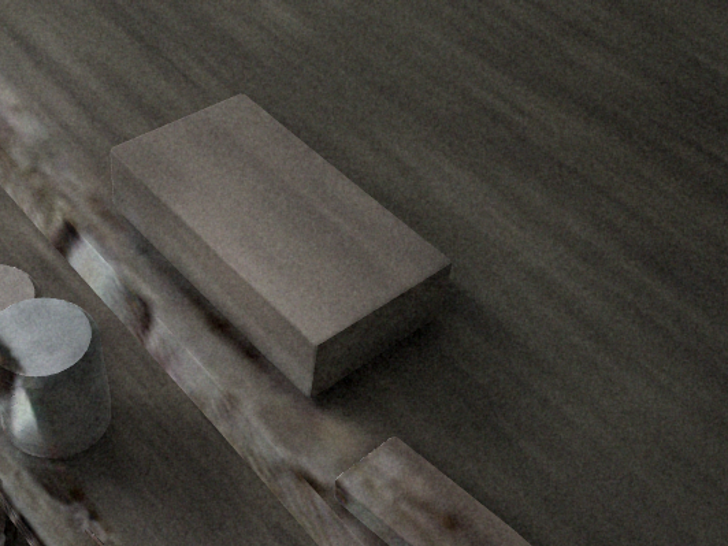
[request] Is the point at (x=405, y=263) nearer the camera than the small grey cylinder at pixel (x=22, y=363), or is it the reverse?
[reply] point at (x=405, y=263)
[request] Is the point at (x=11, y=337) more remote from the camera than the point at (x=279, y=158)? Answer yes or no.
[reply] Yes.
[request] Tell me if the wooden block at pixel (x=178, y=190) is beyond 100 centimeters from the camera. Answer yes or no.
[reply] No.
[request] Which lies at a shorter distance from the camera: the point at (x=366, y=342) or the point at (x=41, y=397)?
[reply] point at (x=366, y=342)
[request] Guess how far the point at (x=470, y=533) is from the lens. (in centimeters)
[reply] 32.8
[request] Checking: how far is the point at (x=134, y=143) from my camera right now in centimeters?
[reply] 40.7
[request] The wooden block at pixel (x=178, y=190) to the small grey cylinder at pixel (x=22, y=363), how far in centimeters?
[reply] 36.4
